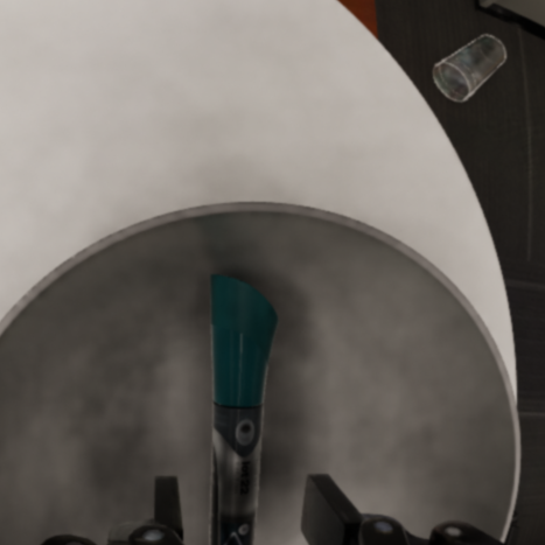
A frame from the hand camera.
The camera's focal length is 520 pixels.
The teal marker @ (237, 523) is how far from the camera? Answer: Roughly 15.4 cm.
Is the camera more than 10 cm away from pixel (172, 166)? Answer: Yes.
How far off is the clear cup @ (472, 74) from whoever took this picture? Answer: Approximately 93.6 cm.
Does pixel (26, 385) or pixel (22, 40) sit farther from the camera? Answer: Pixel (22, 40) sits farther back.
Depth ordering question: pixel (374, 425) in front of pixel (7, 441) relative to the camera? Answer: No.
